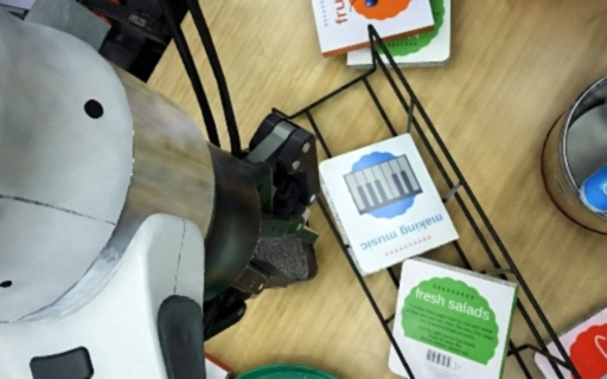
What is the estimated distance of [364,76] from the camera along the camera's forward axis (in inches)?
20.16

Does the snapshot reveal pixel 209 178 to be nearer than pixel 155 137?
No

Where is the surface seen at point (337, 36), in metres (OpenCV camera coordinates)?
(0.030, -0.135, 0.499)

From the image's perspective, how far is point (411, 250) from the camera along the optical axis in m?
0.46

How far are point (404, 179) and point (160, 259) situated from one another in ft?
1.10

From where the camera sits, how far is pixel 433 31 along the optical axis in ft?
1.62

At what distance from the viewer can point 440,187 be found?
1.611ft

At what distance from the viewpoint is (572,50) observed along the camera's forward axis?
0.48m

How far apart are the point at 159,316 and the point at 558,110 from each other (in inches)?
16.44

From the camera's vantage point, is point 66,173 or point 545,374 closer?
point 66,173

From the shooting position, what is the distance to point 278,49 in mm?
539

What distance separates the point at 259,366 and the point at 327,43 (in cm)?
29.3

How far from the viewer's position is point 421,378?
45.6 centimetres

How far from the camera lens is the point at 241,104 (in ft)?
1.77

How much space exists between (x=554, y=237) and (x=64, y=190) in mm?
424

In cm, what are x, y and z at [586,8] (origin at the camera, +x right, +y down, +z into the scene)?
(23.9, -15.3, 48.1)

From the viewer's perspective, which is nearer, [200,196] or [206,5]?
[200,196]
